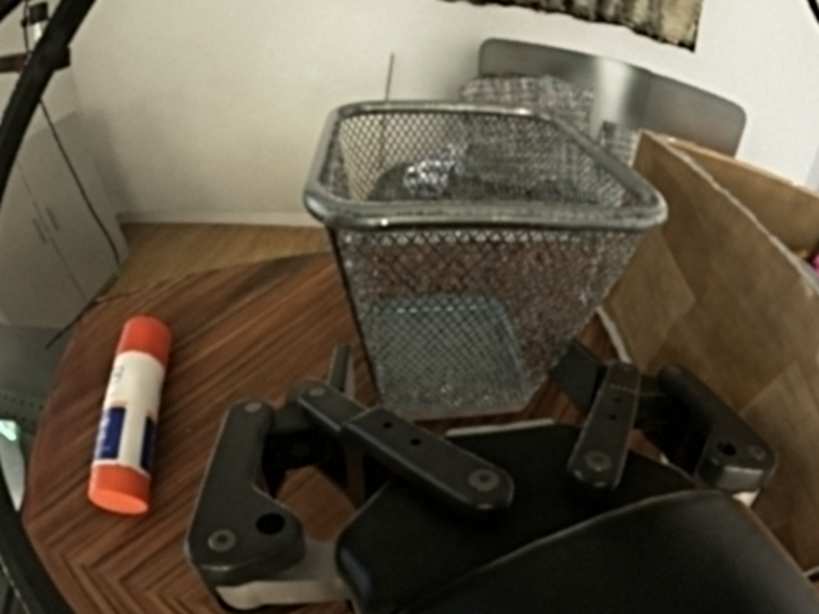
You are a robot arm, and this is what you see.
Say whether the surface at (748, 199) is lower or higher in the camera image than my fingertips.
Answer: In the camera image, the surface at (748, 199) appears higher than the fingertips.
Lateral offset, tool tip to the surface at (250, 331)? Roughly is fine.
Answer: I'd say 10 centimetres left.
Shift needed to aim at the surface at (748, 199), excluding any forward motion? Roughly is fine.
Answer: 20 centimetres right and 8 centimetres up, roughly.
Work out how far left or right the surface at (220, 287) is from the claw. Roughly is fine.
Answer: Best guess: 13 centimetres left.
